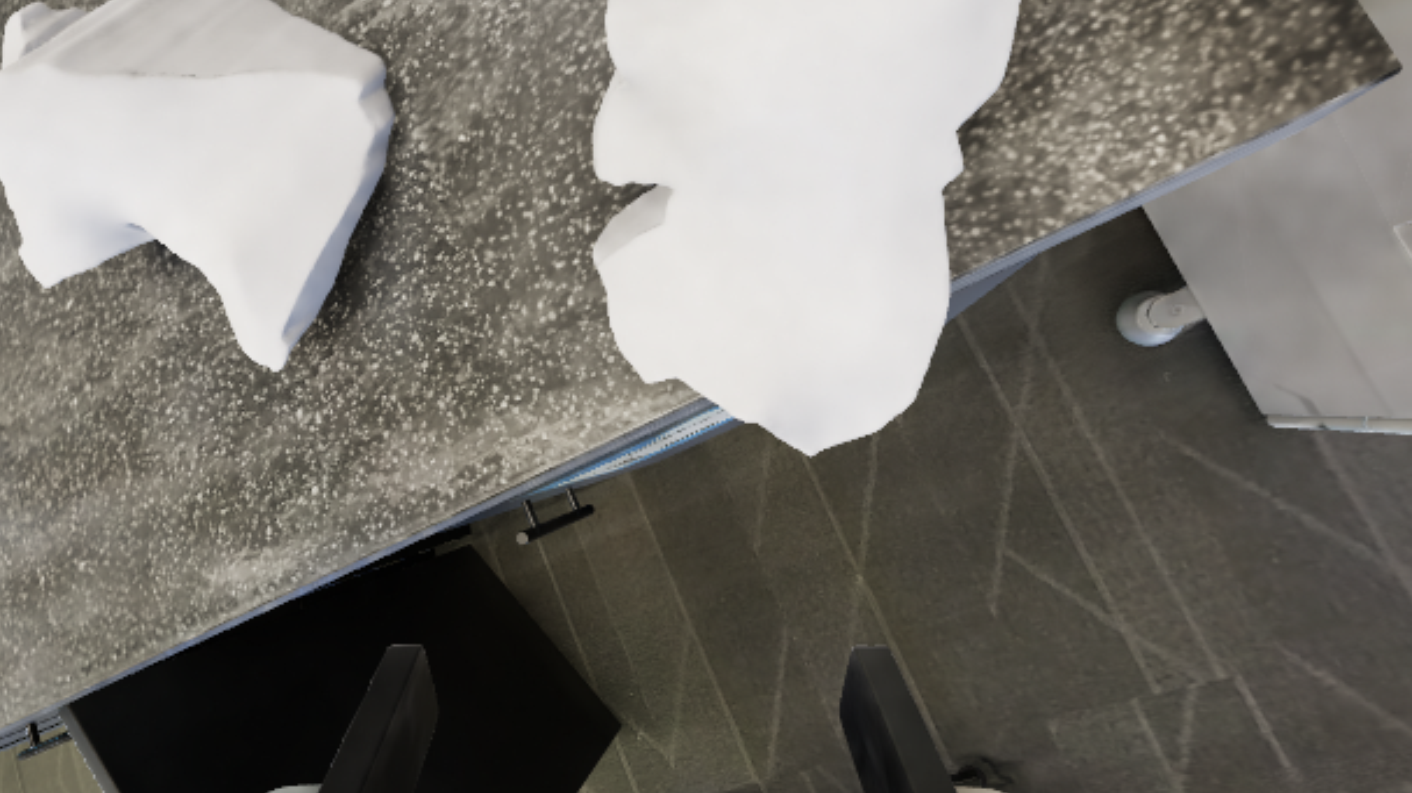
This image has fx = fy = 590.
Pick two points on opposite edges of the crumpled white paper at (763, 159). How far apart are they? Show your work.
True size ≈ 9.2 cm
Endpoints: (595, 118), (943, 203)
Size in the image = √((943 - 595)² + (203 - 118)²) = 358 px
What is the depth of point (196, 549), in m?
0.266
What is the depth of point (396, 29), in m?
0.229
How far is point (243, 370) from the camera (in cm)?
25.6
